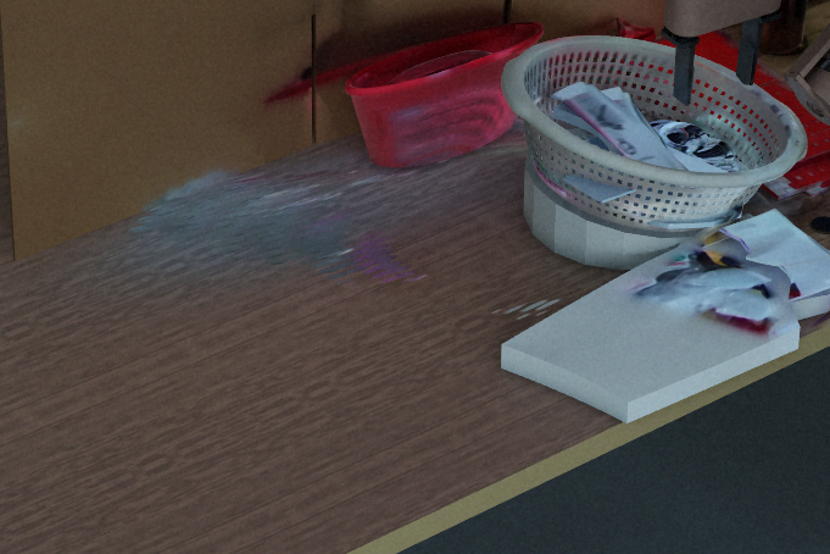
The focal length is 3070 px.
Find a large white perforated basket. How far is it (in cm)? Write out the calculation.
Position in the image: (516, 92)
Opposite edges: (501, 87), (774, 179)
Apparent span = sqrt((774 - 501)**2 + (179 - 87)**2) = 288 px
Real span ~ 32.5 cm
Depth = focal length * real span / apparent span = 3070 * 32.5 / 288 = 346.4 cm
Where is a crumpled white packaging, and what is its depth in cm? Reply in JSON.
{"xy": [727, 270], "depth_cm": 344.7}
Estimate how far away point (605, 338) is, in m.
3.339
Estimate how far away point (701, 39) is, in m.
3.897
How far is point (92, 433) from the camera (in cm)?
325.6
